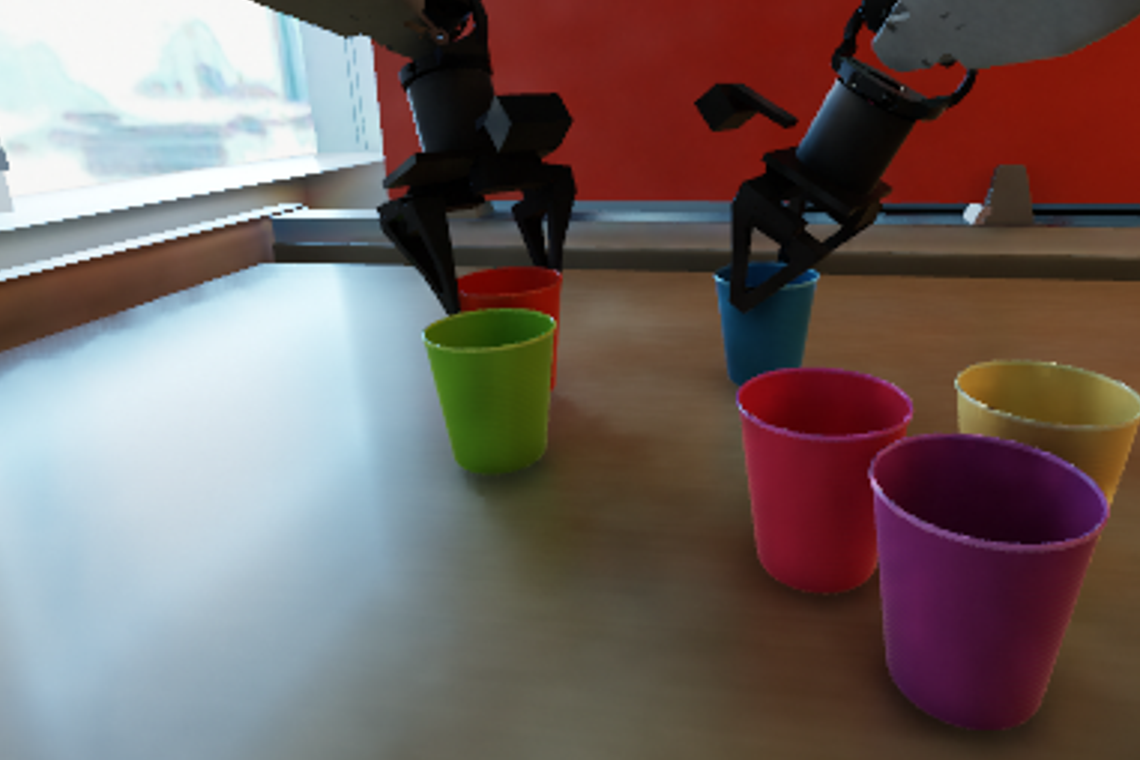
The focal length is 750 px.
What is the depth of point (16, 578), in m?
0.347
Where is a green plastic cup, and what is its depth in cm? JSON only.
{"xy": [483, 381], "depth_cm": 40.4}
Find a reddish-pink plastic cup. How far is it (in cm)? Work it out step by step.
Position in the image: (800, 525)
Endpoints: (824, 368), (824, 592)
Span in pixels = 592 - 368 = 224 px
Physical span ≈ 10.2 cm
Distance from the camera = focal length · physical span / span in pixels = 750 · 10.2 / 224 = 34.2 cm
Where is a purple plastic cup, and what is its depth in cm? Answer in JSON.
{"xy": [955, 590], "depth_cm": 23.5}
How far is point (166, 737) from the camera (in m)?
0.260
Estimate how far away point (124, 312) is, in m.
0.768
